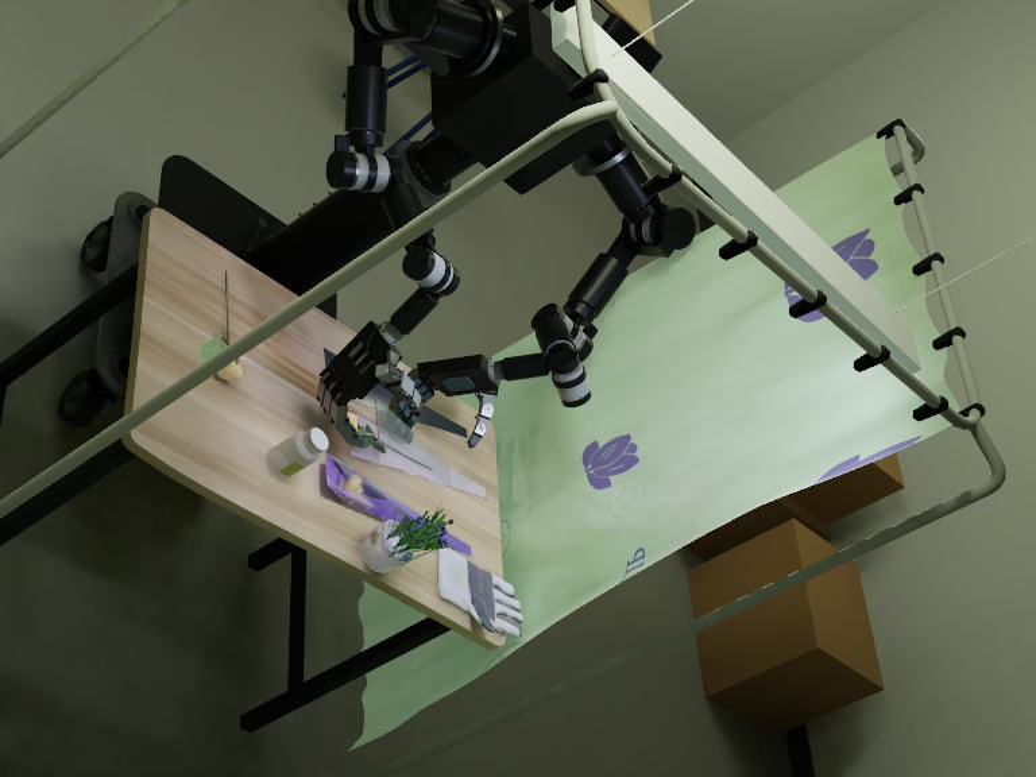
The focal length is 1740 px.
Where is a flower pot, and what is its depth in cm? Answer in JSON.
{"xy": [401, 538], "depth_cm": 339.0}
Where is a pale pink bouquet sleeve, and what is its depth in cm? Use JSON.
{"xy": [425, 459], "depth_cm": 368.2}
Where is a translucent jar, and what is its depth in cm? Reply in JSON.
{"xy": [298, 457], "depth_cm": 327.0}
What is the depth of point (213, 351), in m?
3.334
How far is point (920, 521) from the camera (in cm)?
318.9
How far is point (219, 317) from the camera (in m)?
3.403
